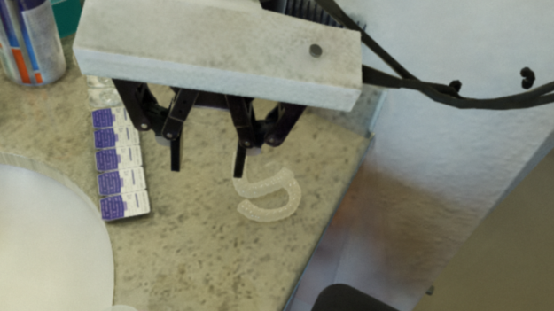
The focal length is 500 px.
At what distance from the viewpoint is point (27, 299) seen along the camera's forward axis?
56.1 cm

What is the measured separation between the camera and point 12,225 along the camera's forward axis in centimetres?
59.1

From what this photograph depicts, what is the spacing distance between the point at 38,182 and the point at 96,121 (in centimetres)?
8.8

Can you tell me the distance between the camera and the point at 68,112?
574 millimetres

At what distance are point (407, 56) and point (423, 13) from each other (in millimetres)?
52

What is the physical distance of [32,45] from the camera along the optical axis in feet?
1.812

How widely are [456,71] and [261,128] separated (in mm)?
242

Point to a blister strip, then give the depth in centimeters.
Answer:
(117,126), 55.8 centimeters

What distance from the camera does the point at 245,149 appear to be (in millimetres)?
398

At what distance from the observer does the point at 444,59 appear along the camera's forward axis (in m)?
0.510

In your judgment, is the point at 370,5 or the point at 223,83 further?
the point at 370,5

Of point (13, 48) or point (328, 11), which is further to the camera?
point (13, 48)

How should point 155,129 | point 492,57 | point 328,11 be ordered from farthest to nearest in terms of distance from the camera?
point 492,57, point 155,129, point 328,11

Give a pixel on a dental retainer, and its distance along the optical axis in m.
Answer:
(271, 186), 0.526 m

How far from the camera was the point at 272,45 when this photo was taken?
24.4 centimetres

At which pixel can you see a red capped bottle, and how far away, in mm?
[11,15], 521 mm

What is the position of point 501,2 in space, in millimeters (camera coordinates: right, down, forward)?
(206, -141, 446)

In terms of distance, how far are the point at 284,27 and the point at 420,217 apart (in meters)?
0.494

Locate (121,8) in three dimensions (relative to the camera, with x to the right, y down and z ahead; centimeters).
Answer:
(-7.1, -6.8, 24.0)

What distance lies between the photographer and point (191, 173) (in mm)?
540
